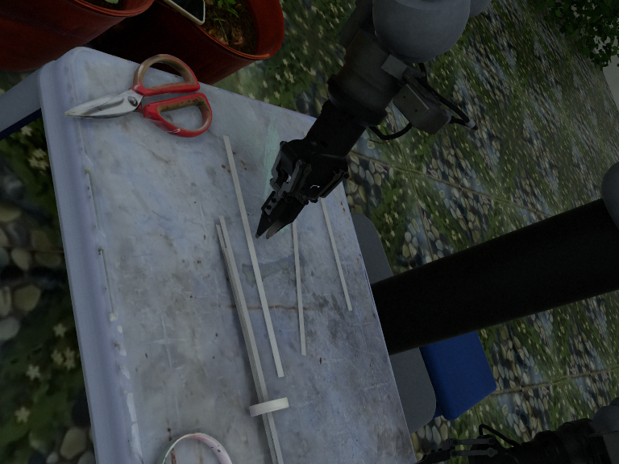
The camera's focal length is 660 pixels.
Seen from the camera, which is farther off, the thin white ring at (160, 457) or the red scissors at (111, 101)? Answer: Between the thin white ring at (160, 457) and the red scissors at (111, 101), the greater distance from the camera belongs to the red scissors.
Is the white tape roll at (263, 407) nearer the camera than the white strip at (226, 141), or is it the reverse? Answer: In the depth comparison of the white tape roll at (263, 407) and the white strip at (226, 141), the closer one is the white tape roll.
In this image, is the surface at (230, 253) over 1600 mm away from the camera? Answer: no
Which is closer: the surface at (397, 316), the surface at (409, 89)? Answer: Of the surface at (397, 316) and the surface at (409, 89), the one in front from the camera's view is the surface at (409, 89).
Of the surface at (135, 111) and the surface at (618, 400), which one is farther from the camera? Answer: Checking the surface at (618, 400) against the surface at (135, 111), the farther from the camera turns out to be the surface at (618, 400).
